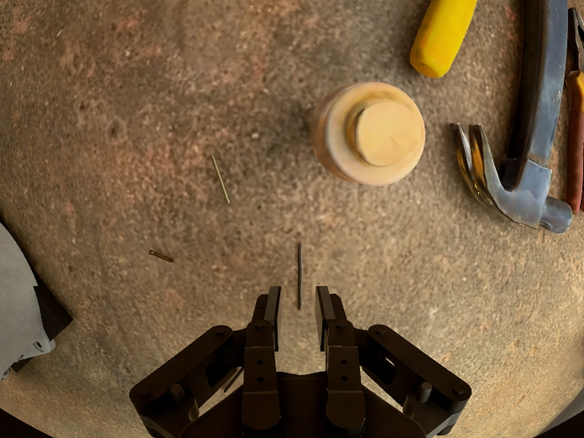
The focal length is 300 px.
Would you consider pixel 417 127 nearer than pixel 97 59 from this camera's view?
Yes

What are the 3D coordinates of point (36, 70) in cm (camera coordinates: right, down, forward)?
(-20.8, -11.9, 15.6)

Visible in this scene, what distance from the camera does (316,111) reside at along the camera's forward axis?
114 mm

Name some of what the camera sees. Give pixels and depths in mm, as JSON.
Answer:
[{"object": "small turned wooden post", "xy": [383, 152], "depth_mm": 85}]

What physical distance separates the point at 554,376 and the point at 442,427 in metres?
0.376

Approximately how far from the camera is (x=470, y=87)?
0.533 ft

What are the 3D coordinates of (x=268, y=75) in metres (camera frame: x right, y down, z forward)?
(-0.014, -0.086, 0.164)

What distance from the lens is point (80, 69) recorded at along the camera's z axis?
6.28 inches

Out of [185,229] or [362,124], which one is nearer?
[362,124]

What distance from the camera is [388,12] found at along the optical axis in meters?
0.150

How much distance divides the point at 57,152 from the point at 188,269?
142 millimetres

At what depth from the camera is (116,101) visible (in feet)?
0.550

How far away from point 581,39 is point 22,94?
481 millimetres

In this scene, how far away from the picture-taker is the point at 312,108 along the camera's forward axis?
17.0 cm

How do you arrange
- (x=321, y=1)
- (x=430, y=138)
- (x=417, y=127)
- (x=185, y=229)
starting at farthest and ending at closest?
(x=185, y=229)
(x=430, y=138)
(x=321, y=1)
(x=417, y=127)

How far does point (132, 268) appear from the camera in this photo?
20.5 cm

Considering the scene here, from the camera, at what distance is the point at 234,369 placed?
0.433 feet

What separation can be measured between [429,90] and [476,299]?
0.170 m
